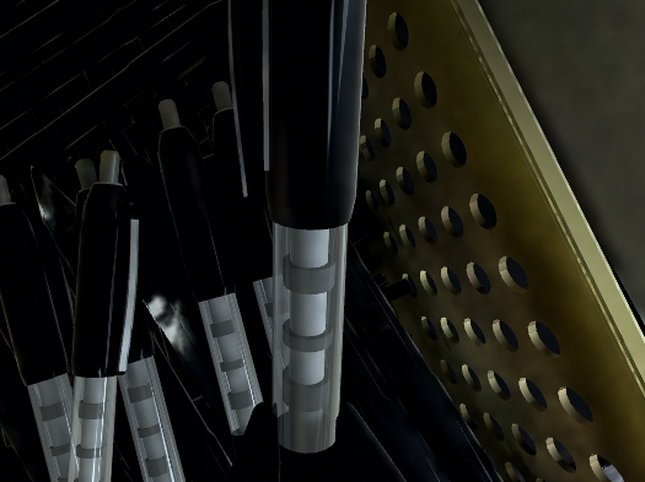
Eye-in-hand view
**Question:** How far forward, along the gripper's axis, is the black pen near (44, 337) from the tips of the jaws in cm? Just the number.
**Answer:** 4.9

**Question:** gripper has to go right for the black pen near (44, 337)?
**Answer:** no

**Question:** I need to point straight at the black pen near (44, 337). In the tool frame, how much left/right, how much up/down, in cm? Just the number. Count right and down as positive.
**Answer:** [-6.2, 2.3]

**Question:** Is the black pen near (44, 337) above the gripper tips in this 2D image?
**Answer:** yes

